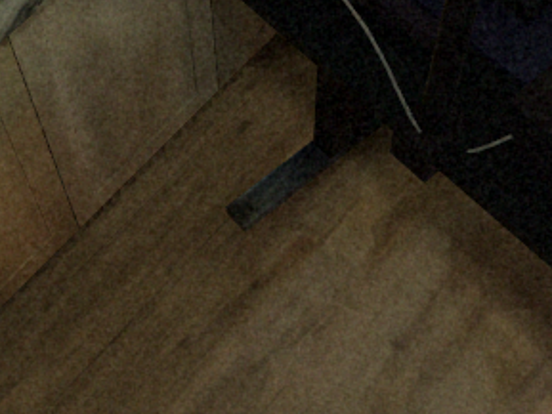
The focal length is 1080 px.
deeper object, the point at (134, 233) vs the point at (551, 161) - The point at (134, 233)
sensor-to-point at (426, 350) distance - 208 centimetres
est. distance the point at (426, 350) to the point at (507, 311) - 17 centimetres
